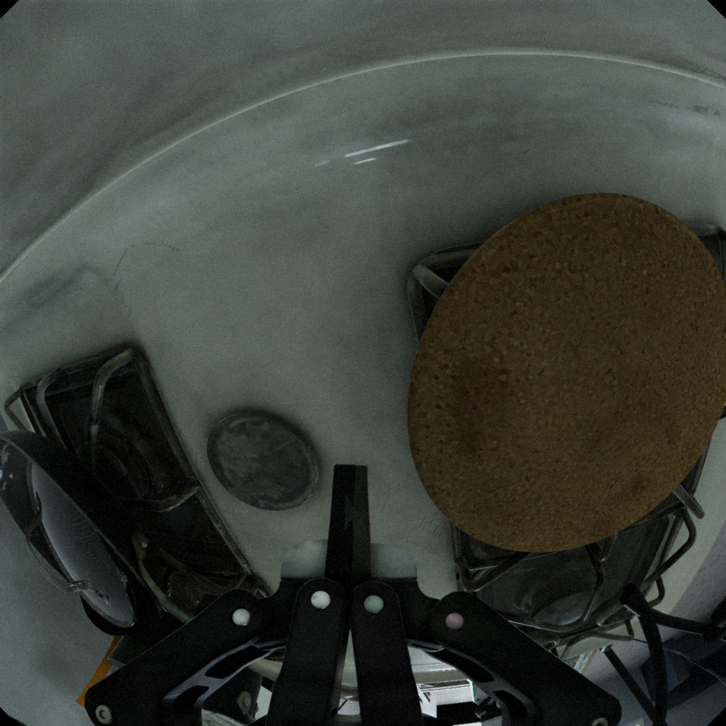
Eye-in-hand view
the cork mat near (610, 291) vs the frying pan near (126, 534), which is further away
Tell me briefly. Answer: The frying pan is deeper.
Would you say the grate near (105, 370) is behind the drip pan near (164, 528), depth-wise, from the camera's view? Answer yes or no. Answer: no
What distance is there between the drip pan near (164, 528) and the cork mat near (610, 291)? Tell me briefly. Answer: Estimated: 398 mm.
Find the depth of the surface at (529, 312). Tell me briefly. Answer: Roughly 114 mm.
